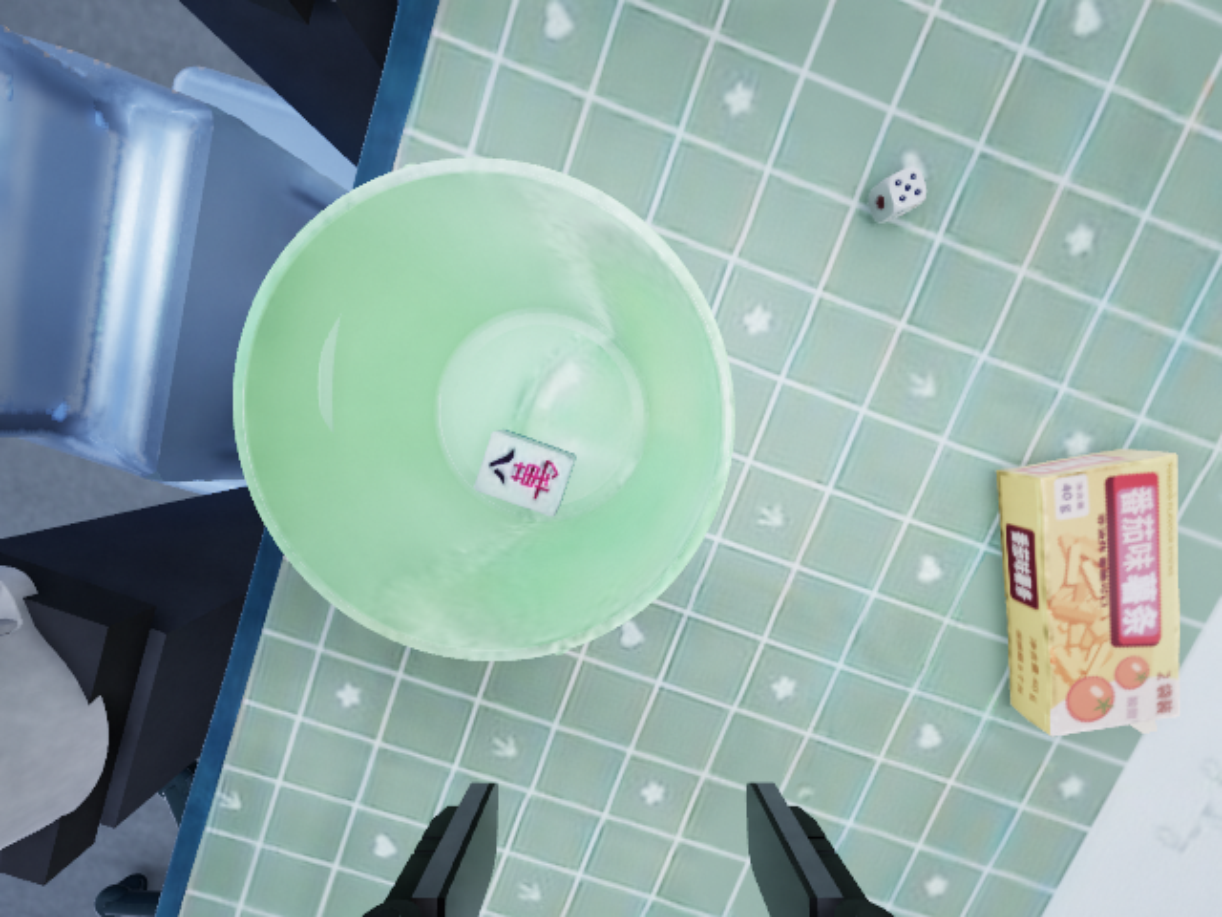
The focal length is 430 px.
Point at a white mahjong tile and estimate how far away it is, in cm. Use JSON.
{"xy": [522, 465], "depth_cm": 21.6}
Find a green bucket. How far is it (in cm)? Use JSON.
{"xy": [617, 367], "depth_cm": 23.2}
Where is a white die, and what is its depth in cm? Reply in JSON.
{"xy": [890, 193], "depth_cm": 20.8}
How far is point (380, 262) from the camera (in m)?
0.144
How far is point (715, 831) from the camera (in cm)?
26.9
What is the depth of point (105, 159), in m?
0.251
